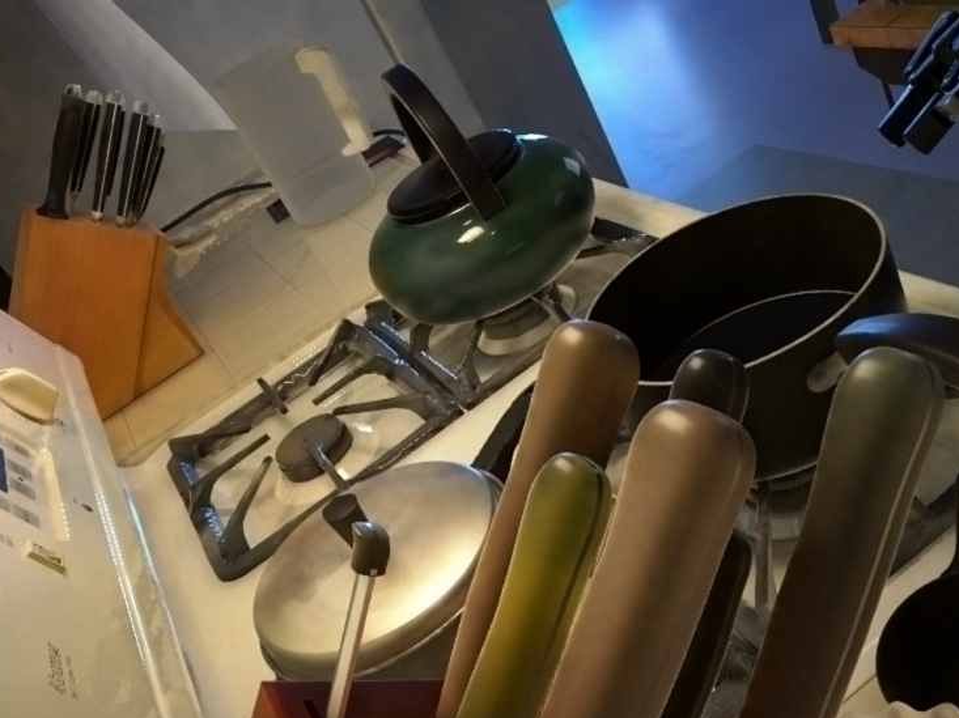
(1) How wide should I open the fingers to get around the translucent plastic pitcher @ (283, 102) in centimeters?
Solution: 14.9 cm.
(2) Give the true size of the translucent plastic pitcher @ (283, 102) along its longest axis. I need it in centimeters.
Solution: 23.1 cm.
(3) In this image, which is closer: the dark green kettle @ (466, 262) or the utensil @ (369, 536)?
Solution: The utensil.
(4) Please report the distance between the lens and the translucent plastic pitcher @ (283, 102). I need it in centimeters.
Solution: 133.1 cm.
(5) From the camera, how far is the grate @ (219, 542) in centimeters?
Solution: 84.7 cm.
